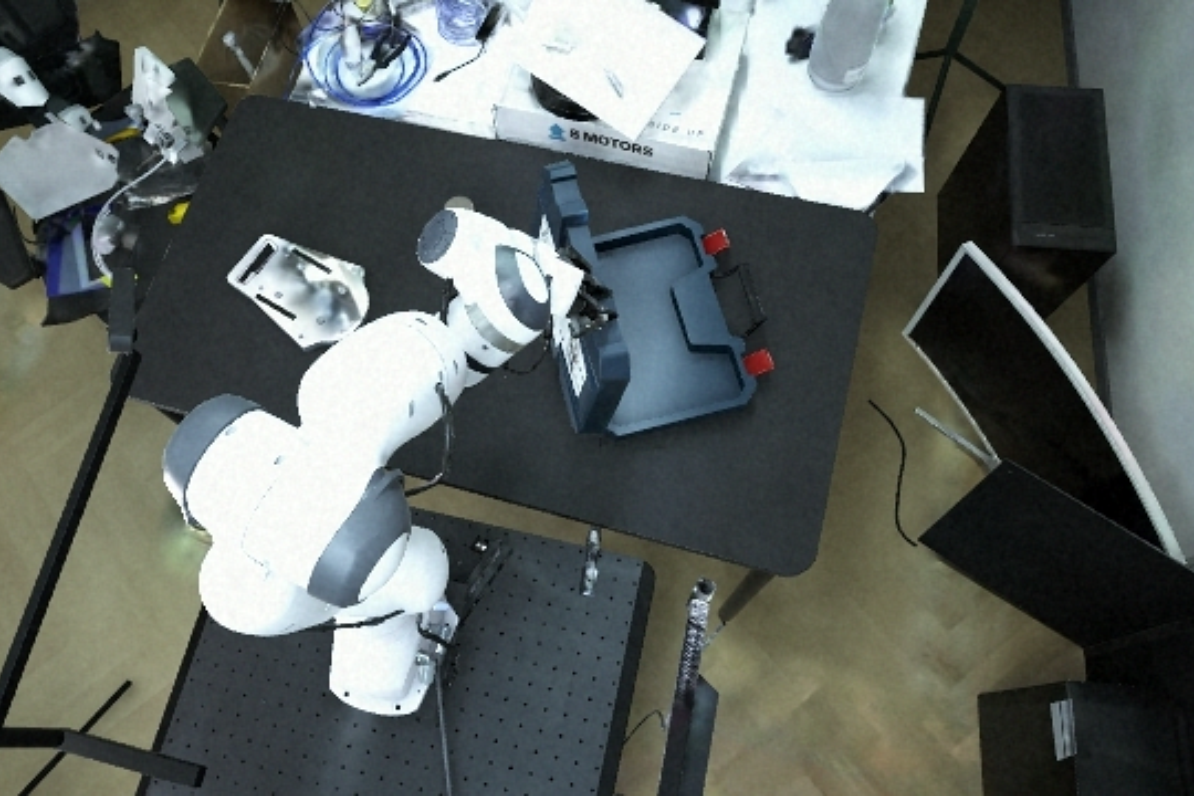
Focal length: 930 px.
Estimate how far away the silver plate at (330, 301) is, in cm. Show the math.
Real size ≈ 16.6 cm
Edges: (275, 322), (333, 256)
Apparent size = √((333 − 275)² + (322 − 256)²) = 88 px
Depth = focal length × real size / apparent size = 930 × 16.6 / 88 = 175.4 cm
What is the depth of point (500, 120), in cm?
179.9
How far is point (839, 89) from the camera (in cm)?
180.6
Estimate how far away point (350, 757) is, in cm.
136.5
